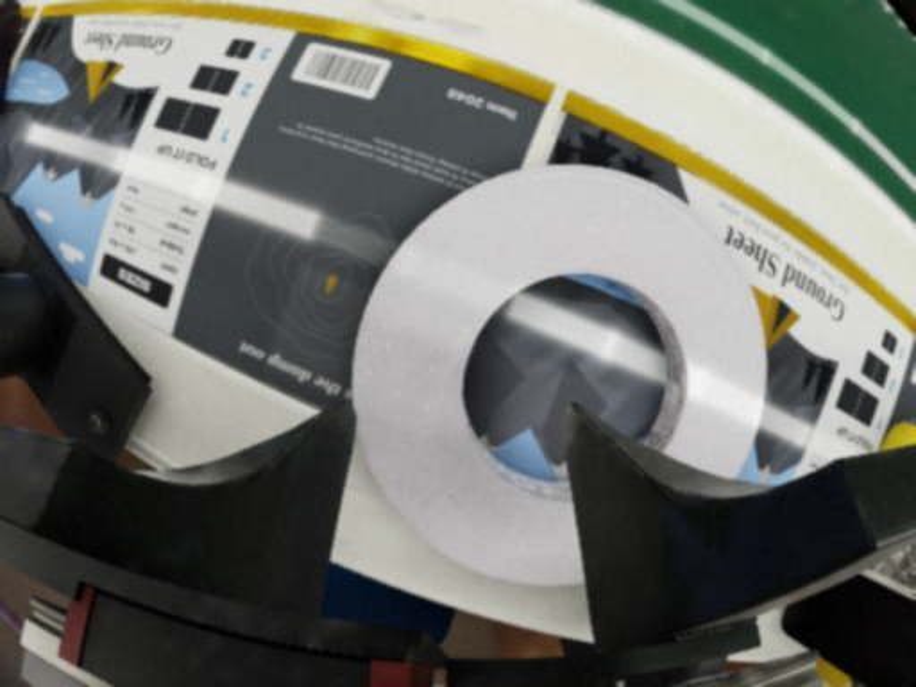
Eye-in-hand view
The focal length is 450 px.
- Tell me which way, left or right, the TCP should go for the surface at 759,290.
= right
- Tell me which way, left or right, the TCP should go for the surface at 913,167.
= right
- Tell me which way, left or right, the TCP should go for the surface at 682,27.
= right
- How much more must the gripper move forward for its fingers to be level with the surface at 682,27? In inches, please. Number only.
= 7.4
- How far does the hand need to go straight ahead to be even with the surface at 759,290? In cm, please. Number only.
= 8.1
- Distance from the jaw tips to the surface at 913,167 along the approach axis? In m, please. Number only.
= 0.156
